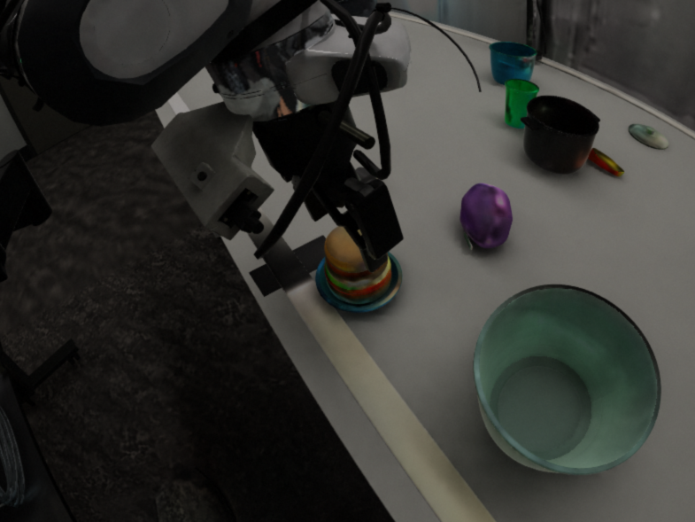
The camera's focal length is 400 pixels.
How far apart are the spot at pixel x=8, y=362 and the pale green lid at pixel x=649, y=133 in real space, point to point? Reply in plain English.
That's roughly 1211 mm.
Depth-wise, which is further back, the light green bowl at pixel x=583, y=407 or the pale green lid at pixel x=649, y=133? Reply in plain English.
That's the pale green lid.
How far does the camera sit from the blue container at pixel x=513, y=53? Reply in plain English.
Roughly 793 mm.
